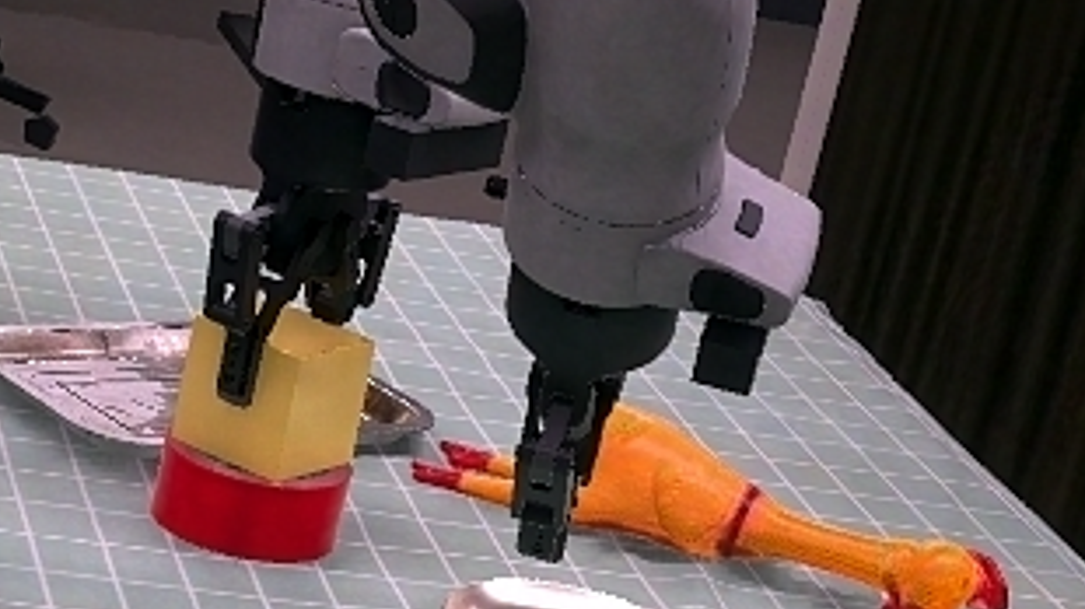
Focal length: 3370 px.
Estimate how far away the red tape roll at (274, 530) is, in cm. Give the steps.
Physical span ≈ 9.9 cm
Edges: (154, 483), (338, 519)
Span in pixels = √((338 - 154)² + (519 - 483)²) = 187 px
Distance from the camera = focal length · physical span / span in pixels = 3370 · 9.9 / 187 = 178.4 cm
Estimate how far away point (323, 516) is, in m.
1.761
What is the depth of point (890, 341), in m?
2.799
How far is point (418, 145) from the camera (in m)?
1.648
